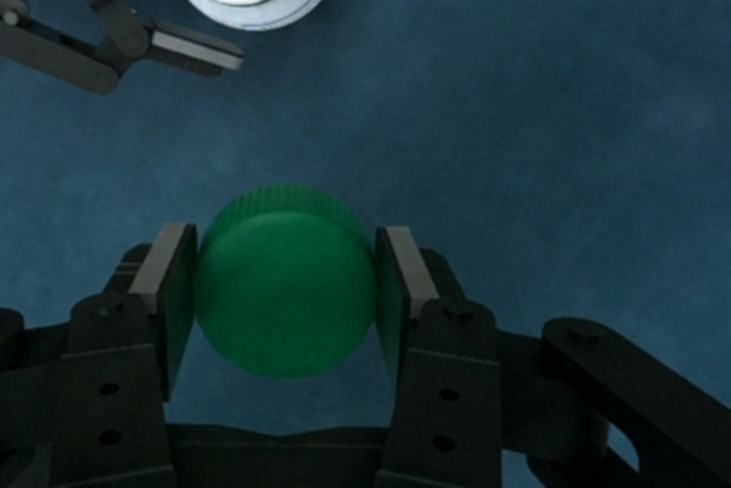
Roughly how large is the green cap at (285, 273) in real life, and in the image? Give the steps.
Real span ≈ 4.3 cm
Endpoints: (285, 183), (285, 378)
Span in pixels = 378 - 183 = 195 px
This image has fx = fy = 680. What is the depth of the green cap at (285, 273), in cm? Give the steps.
Depth = focal length × real span / span in pixels = 680 × 4.3 / 195 = 15.0 cm
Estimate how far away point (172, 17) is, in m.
0.367
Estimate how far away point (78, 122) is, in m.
0.385
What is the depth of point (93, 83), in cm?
25.8
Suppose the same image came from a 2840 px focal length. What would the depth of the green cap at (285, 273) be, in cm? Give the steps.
Depth = focal length × real span / span in pixels = 2840 × 4.3 / 195 = 62.6 cm
